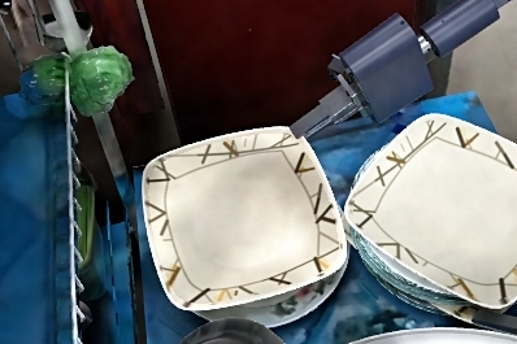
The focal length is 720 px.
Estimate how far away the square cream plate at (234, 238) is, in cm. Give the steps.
Actual span ~ 22.1 cm
Edges: (148, 240), (333, 194)
Span in pixels = sqrt((333 - 148)**2 + (240 - 194)**2) = 191 px
Depth = focal length * actual span / span in pixels = 720 * 22.1 / 191 = 83.3 cm
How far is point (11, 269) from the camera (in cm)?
70.6
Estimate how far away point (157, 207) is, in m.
0.857
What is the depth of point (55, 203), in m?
0.747
